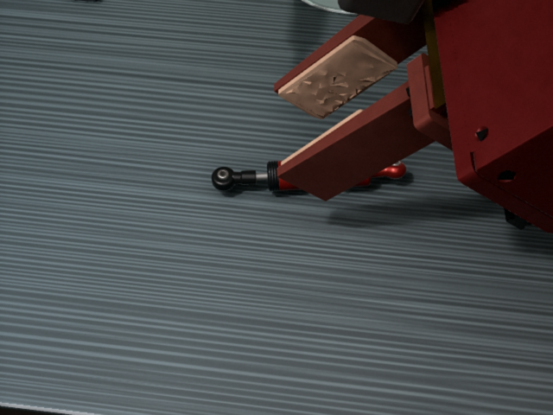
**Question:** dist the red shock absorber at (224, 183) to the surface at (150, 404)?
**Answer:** roughly 8.8 centimetres

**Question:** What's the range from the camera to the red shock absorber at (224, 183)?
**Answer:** roughly 42.6 centimetres

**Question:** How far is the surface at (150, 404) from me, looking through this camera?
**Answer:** roughly 38.7 centimetres

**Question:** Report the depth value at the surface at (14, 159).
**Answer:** roughly 44.6 centimetres

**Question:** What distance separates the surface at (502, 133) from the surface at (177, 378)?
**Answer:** roughly 15.2 centimetres

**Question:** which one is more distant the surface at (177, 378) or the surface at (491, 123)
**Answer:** the surface at (177, 378)

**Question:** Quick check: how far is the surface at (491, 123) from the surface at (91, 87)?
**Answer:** roughly 21.0 centimetres

